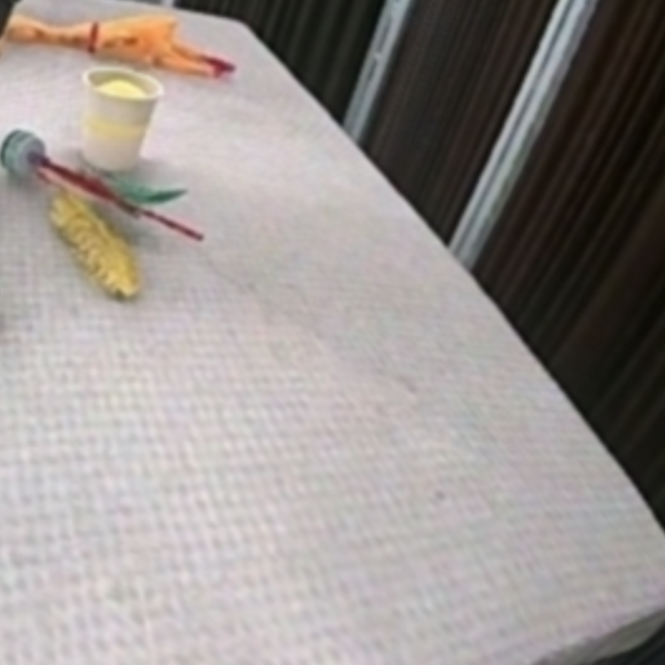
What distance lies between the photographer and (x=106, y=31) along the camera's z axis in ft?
2.613

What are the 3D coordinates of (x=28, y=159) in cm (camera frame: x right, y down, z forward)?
(-24.4, -13.9, 50.6)

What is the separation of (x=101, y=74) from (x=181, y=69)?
300 mm

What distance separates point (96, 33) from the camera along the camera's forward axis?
793mm

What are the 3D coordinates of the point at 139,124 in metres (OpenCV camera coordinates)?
(-0.165, -0.179, 0.556)

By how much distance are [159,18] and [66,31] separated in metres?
0.124

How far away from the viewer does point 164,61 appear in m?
0.827

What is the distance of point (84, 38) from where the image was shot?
79.2 centimetres

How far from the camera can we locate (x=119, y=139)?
0.556 m

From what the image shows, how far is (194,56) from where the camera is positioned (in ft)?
2.903

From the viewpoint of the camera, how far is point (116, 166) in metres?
0.576

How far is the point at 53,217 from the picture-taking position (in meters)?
0.480

